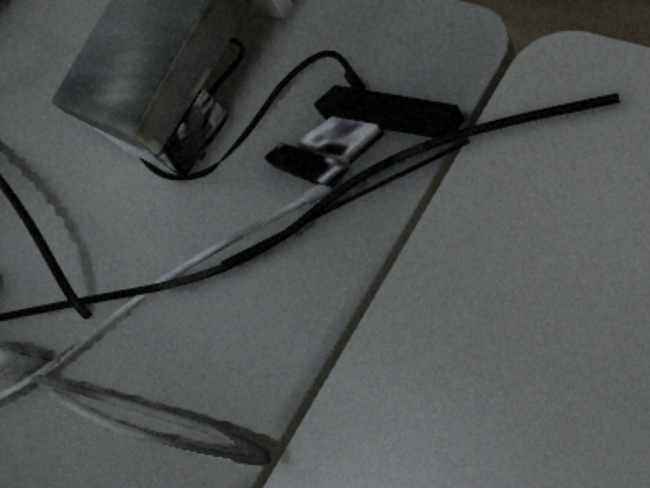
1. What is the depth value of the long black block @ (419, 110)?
15.9 inches
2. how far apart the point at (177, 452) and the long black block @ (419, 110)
10.0 inches
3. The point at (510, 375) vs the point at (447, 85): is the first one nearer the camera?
yes
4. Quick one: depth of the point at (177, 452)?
16.5 inches
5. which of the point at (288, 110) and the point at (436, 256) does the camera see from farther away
the point at (288, 110)
